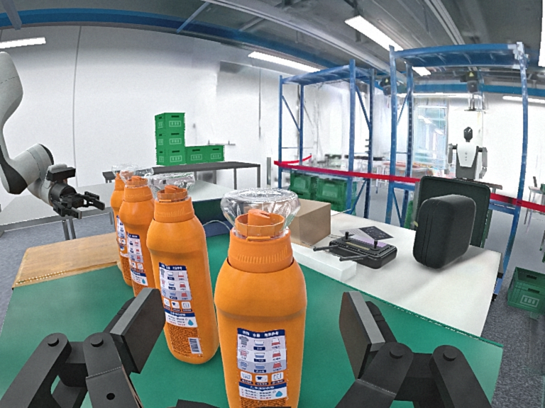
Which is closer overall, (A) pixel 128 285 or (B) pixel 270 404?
(B) pixel 270 404

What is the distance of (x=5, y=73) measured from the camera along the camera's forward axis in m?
0.40

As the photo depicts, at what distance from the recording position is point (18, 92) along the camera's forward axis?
45.5cm

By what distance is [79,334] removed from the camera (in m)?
0.39

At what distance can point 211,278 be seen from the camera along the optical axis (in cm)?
66.4

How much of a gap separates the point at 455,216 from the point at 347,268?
1.180 ft

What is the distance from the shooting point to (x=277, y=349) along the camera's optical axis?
0.725 feet

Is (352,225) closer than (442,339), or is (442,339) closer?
(442,339)

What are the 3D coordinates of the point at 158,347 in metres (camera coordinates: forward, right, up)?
(0.400, -0.204, -0.257)

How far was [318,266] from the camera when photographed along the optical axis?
2.375 ft

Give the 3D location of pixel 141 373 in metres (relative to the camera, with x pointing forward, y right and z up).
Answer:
(0.333, -0.210, -0.273)

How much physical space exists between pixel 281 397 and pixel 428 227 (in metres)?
0.65

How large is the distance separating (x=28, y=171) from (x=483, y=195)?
1.82 m

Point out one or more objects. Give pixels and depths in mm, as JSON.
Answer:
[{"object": "black case", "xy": [456, 222], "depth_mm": 663}, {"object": "amber sheet", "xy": [42, 258], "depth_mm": 656}, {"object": "orange bottle", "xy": [172, 255], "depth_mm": 324}, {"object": "black electronic controller", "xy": [378, 251], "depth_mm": 766}]

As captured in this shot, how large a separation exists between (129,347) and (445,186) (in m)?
1.51

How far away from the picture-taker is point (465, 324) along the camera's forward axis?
0.44 metres

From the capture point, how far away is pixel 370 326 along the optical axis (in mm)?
87
